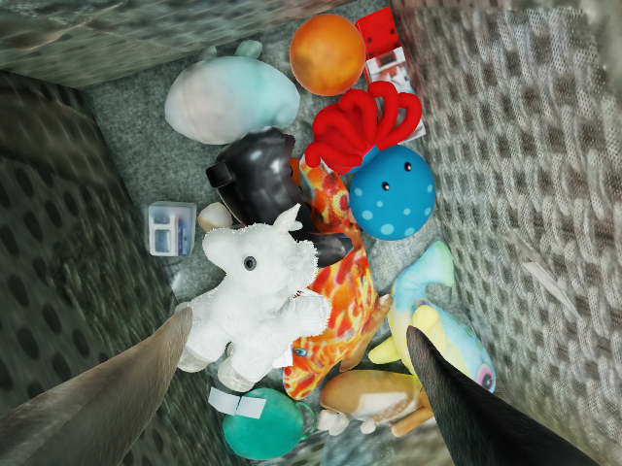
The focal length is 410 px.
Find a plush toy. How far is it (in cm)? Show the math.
Position in the image: (204, 101)
Endpoints: (165, 108), (287, 76)
Apparent size = √((287 - 165)² + (108 - 76)²) = 126 px
True size ≈ 11.9 cm
Distance = focal length × true size / apparent size = 410 × 11.9 / 126 = 38.7 cm
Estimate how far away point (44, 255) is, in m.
0.278
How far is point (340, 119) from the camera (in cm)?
37.8
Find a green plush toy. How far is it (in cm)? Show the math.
Position in the image: (254, 429)
Endpoints: (222, 423), (316, 424)
Apparent size = √((316 - 222)² + (424 - 423)²) = 94 px
True size ≈ 10.8 cm
Distance = focal length × true size / apparent size = 410 × 10.8 / 94 = 47.1 cm
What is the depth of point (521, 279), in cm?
37.3
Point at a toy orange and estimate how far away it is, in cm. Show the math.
Position in the image: (338, 53)
Endpoints: (289, 54), (365, 54)
Apparent size = 365 - 289 = 76 px
True size ≈ 7.1 cm
Distance = focal length × true size / apparent size = 410 × 7.1 / 76 = 38.3 cm
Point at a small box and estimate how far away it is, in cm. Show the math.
Position in the image: (178, 232)
Endpoints: (172, 201), (172, 256)
Apparent size = 256 - 201 = 55 px
True size ≈ 5.4 cm
Distance = focal length × true size / apparent size = 410 × 5.4 / 55 = 40.3 cm
